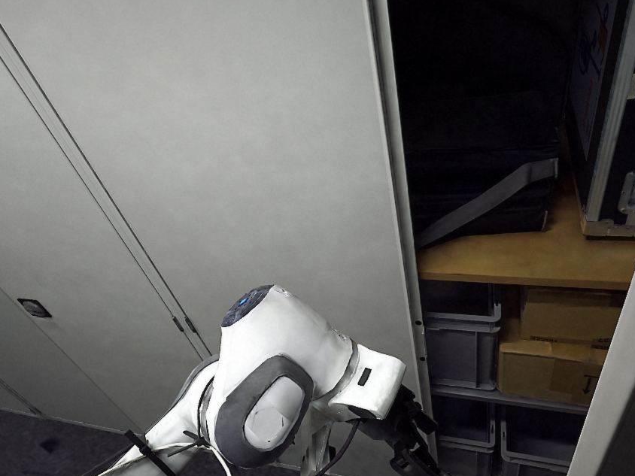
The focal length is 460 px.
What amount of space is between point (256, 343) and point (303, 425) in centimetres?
18.6

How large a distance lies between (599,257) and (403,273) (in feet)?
1.248

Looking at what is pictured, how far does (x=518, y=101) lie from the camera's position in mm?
1026

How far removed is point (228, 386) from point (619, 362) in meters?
0.348

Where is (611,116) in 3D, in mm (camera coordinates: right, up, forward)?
(477, 198, 733)

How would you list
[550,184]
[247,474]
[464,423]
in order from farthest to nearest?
[247,474] → [464,423] → [550,184]

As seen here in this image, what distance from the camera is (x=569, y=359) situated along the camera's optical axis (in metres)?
1.072

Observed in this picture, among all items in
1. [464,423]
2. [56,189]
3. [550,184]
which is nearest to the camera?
[550,184]

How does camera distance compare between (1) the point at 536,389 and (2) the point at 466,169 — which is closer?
(2) the point at 466,169

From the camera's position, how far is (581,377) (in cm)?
110.2

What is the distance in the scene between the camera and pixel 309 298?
3.542 feet

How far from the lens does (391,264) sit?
92.2 centimetres

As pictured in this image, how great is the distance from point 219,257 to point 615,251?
825 millimetres

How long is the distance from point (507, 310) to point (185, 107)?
931 mm

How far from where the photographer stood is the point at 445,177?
3.269 feet

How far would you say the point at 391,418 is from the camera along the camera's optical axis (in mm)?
544

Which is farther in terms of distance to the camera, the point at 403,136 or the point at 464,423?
the point at 464,423

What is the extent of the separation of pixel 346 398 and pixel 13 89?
834mm

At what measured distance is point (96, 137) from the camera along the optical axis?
89.3 centimetres

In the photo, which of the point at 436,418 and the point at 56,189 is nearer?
the point at 56,189

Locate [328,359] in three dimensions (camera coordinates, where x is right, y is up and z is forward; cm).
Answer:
(1.2, -13.2, 51.0)

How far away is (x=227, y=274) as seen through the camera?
3.606 ft

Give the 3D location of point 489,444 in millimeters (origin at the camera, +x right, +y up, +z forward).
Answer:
(546, -653, 1478)
